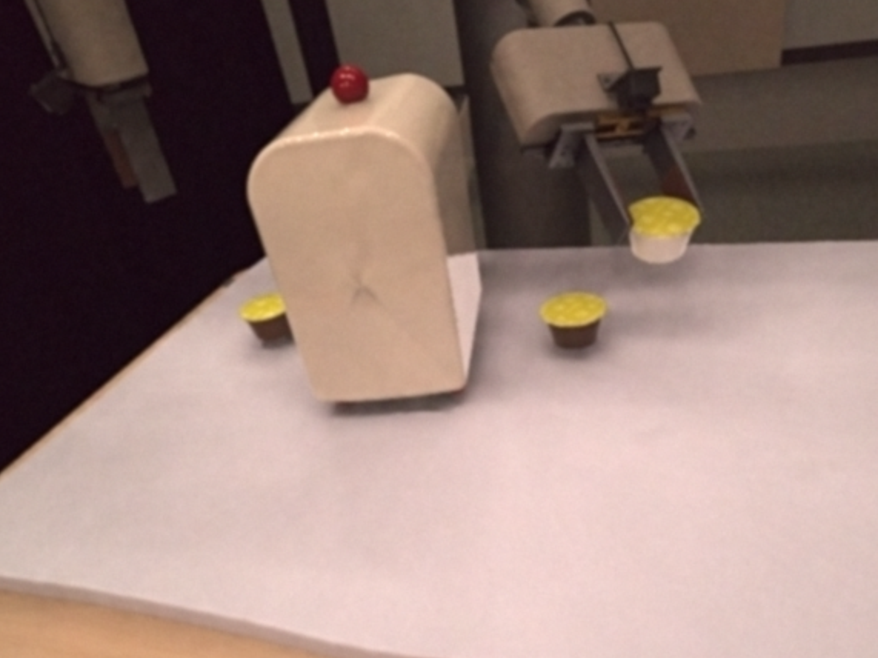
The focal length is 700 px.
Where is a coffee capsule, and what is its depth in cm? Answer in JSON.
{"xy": [575, 325], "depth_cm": 53.7}
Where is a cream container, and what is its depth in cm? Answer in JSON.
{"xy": [359, 315], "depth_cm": 48.7}
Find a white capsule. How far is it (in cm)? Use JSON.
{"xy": [666, 219], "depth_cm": 50.0}
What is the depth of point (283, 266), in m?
0.472
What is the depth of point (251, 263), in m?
2.204
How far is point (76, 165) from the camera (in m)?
1.545
